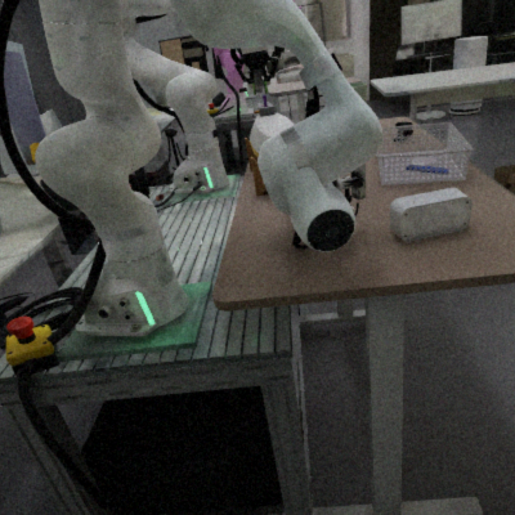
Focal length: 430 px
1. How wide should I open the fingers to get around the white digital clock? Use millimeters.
around 77 mm
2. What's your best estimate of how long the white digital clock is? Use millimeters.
around 143 mm
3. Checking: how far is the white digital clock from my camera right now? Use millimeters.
around 757 mm
